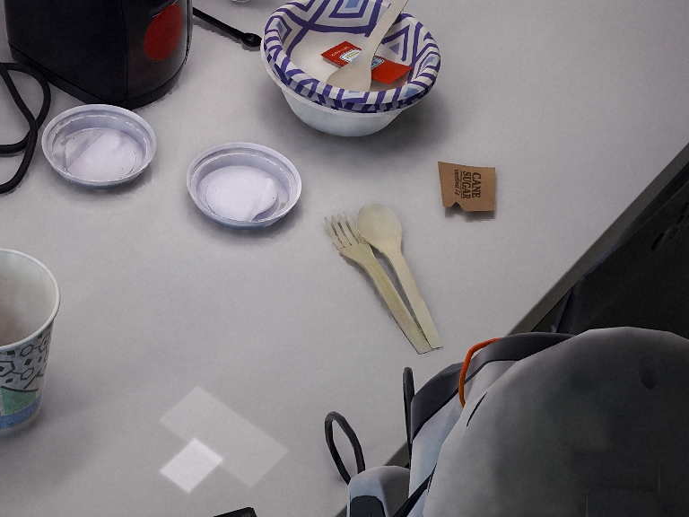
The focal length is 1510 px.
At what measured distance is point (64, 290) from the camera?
3.745 ft

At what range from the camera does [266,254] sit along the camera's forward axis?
1.194 m

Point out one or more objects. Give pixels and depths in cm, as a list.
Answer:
- paper cup (7,302): 103.8 cm
- white lid (252,191): 123.8 cm
- wooden utensils (388,288): 117.3 cm

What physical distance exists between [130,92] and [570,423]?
2.957ft

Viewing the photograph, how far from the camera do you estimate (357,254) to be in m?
1.201

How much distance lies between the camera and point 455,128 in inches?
52.23

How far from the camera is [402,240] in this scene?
1.224m

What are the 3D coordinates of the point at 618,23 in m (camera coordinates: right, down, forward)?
(0.264, -0.226, 1.462)

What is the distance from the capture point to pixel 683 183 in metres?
1.383

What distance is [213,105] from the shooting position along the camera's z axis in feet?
4.289

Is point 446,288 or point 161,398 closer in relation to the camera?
point 161,398

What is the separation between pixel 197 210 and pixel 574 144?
13.63 inches

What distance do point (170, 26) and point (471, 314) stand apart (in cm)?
34.8

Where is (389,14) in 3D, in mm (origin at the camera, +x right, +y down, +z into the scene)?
(39, -212, 1314)

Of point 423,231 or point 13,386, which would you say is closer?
point 13,386

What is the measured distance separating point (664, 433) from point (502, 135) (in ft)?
3.044

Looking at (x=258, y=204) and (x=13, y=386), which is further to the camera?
(x=258, y=204)

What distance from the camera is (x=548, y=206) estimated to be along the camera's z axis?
4.179ft
